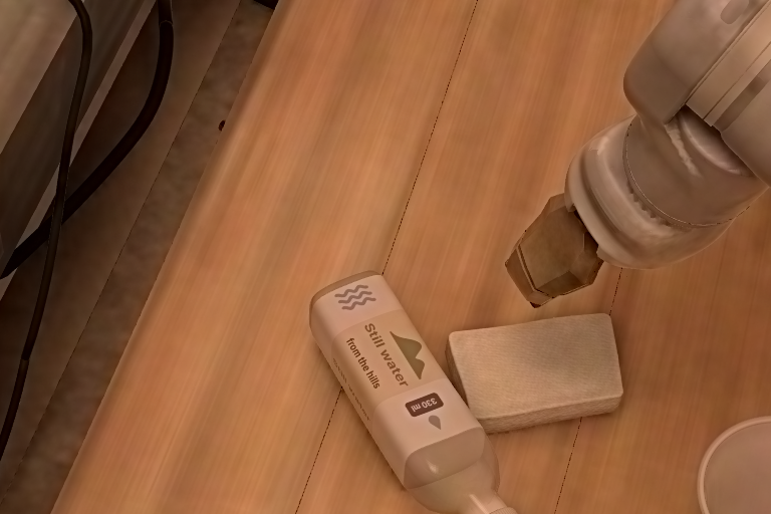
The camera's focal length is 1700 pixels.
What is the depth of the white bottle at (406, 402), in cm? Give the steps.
Real span ≈ 6.2 cm
Edge pixels: (367, 428), (446, 376)
Apparent span = sqrt((446 - 367)^2 + (428 - 376)^2) = 95 px
Depth = focal length * real span / apparent span = 1700 * 6.2 / 95 = 110.9 cm
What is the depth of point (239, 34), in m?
1.964
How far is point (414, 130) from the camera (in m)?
1.289
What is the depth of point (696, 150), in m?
0.850
